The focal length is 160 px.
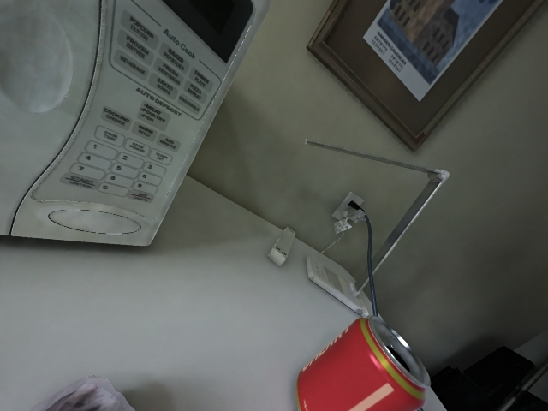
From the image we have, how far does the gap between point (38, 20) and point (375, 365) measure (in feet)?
1.078

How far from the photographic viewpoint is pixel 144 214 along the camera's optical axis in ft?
0.588

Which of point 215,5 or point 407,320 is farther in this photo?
point 407,320

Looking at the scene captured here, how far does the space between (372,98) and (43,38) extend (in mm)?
605

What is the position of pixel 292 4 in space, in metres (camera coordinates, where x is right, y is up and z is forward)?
(0.046, 0.497, 0.393)

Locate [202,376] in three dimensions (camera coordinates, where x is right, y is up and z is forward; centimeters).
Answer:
(-6.6, -15.7, 14.6)

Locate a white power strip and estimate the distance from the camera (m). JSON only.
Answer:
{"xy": [280, 253], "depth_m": 0.369}

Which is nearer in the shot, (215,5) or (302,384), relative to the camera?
(215,5)

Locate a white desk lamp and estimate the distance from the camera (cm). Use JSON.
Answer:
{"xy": [407, 222], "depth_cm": 39.0}

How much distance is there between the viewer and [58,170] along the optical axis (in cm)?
12.9

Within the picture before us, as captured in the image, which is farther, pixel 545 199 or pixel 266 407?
pixel 545 199

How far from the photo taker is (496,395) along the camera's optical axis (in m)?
0.948

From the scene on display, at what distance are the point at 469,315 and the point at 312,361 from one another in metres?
1.323

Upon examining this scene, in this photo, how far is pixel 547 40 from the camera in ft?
1.513

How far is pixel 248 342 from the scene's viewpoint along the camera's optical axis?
194 mm

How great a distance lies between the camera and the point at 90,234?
0.538ft

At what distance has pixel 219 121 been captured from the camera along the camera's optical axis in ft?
1.529

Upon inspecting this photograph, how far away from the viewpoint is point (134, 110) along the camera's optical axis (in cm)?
13.0

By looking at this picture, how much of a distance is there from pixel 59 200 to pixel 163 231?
0.426ft
